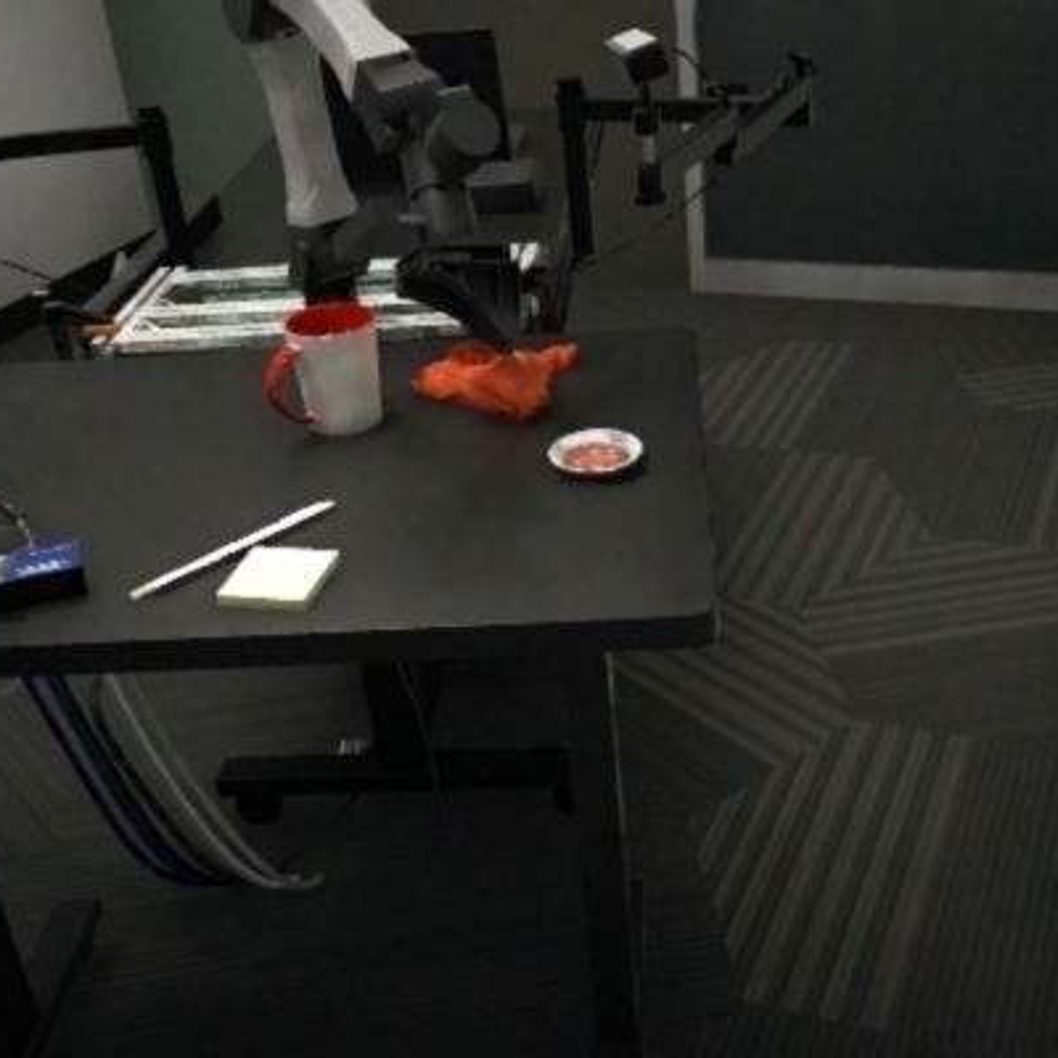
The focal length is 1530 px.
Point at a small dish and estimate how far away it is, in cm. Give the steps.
Location: (577, 461)
Edges: (550, 453), (640, 453)
Size in pixels = 640 − 550 = 90 px
Real size ≈ 8.3 cm
Distance = focal length × real size / size in pixels = 1530 × 8.3 / 90 = 141.1 cm
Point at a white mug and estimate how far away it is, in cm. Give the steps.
Location: (350, 406)
Edges: (318, 304), (326, 433)
Size in pixels = √((326 − 318)² + (433 − 304)²) = 129 px
Real size ≈ 13.2 cm
Distance = focal length × real size / size in pixels = 1530 × 13.2 / 129 = 156.6 cm
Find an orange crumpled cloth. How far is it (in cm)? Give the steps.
Location: (511, 395)
Edges: (409, 383), (550, 383)
Size in pixels = 550 − 409 = 141 px
Real size ≈ 14.8 cm
Distance = focal length × real size / size in pixels = 1530 × 14.8 / 141 = 160.6 cm
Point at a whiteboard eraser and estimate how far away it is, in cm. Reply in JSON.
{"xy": [35, 567], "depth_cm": 126.9}
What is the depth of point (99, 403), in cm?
163.3
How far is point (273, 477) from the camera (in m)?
1.449
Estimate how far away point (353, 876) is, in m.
2.193
